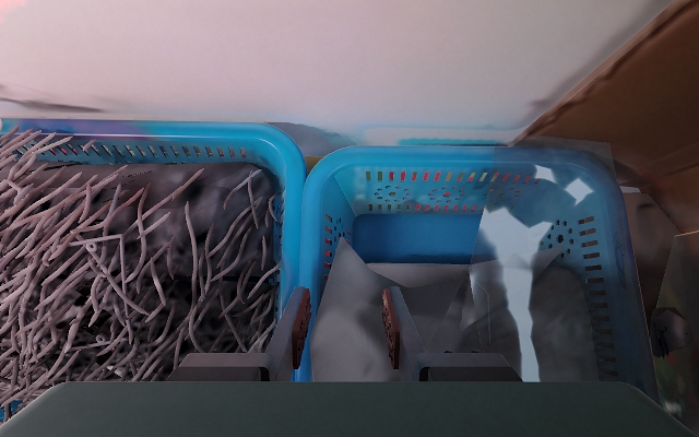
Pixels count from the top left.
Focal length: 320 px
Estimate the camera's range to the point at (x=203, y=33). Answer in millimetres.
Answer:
163 mm
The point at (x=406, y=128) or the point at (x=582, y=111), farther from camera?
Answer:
the point at (x=406, y=128)
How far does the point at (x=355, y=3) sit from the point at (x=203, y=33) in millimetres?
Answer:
78 mm
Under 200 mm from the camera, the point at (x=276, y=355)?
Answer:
yes
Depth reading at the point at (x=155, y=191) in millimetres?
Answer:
201 mm
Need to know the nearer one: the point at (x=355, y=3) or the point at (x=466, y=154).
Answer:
the point at (x=355, y=3)
